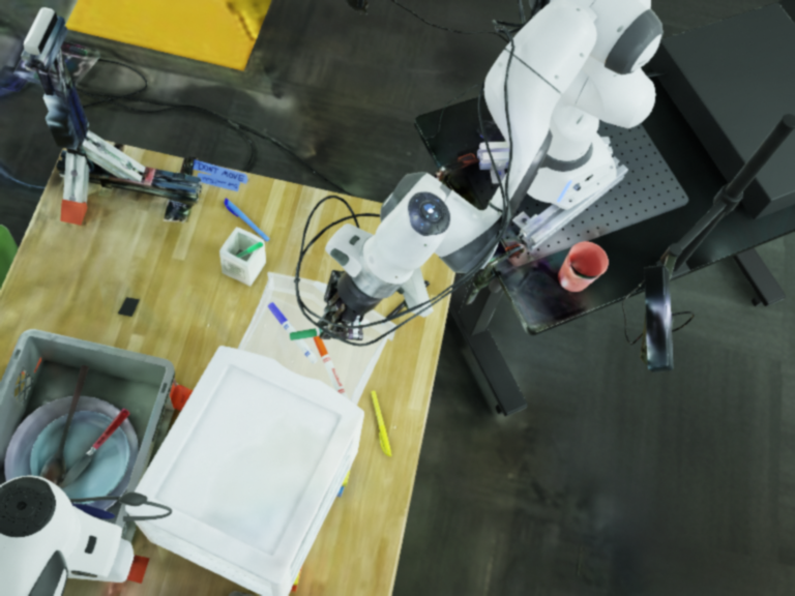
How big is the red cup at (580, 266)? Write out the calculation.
True size ≈ 11.7 cm
Edges: (562, 285), (600, 247)
Size in the image = √((600 − 562)² + (285 − 247)²) = 54 px
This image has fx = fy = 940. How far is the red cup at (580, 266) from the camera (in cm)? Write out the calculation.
Depth = focal length × true size / size in the image = 940 × 11.7 / 54 = 203.7 cm
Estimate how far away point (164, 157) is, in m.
2.09
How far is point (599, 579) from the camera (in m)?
2.54
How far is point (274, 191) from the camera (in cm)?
207.8
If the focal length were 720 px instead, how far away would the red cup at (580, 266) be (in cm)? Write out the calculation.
Depth = focal length × true size / size in the image = 720 × 11.7 / 54 = 156.0 cm
